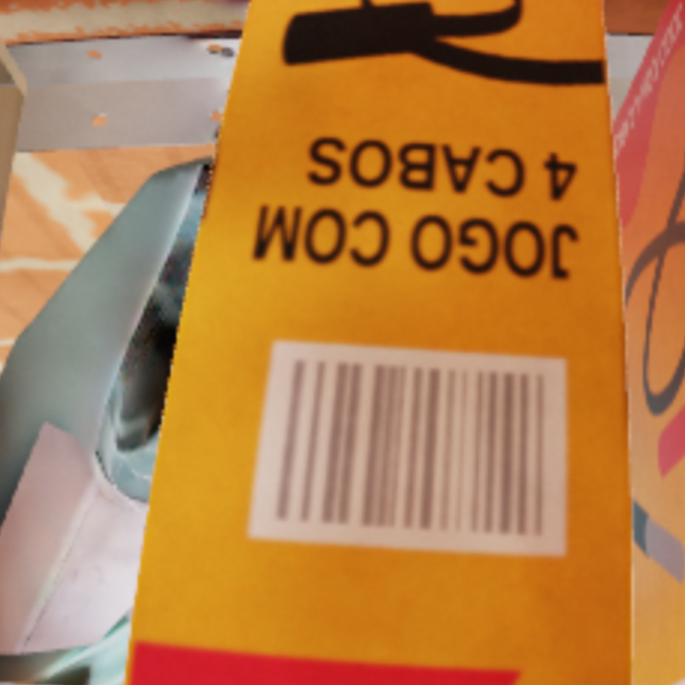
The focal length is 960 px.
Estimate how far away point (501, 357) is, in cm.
11.2
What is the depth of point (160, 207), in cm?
36.7
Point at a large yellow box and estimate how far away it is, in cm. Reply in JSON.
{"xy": [378, 432], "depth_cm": 10.7}
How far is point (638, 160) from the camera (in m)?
0.24
